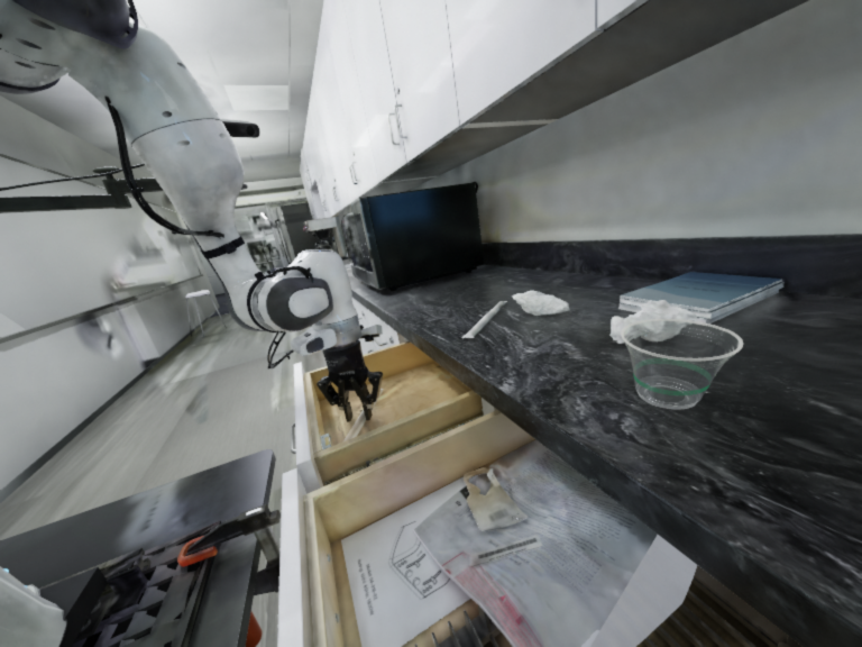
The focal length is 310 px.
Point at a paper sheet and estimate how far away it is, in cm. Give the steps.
Position in the image: (396, 566)
Opposite edges: (402, 509), (426, 630)
Size in pixels = √((426 - 402)² + (630 - 509)²) = 123 px
True size ≈ 13.9 cm
Distance = focal length × true size / size in pixels = 310 × 13.9 / 123 = 35.0 cm
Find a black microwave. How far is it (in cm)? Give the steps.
Position in the image: (437, 230)
Opposite edges: (406, 190), (419, 282)
Size in pixels = √((419 - 406)² + (282 - 190)²) = 93 px
True size ≈ 33.7 cm
Distance = focal length × true size / size in pixels = 310 × 33.7 / 93 = 112.3 cm
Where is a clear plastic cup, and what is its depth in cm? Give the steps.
Position in the image: (691, 353)
Opposite edges: (681, 319), (681, 408)
Size in pixels = 408 - 319 = 89 px
True size ≈ 10.0 cm
Distance = focal length × true size / size in pixels = 310 × 10.0 / 89 = 34.8 cm
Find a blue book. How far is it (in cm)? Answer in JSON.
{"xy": [715, 290], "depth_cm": 56.9}
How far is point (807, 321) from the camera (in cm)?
45.7
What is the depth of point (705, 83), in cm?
60.9
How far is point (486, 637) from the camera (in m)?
0.287
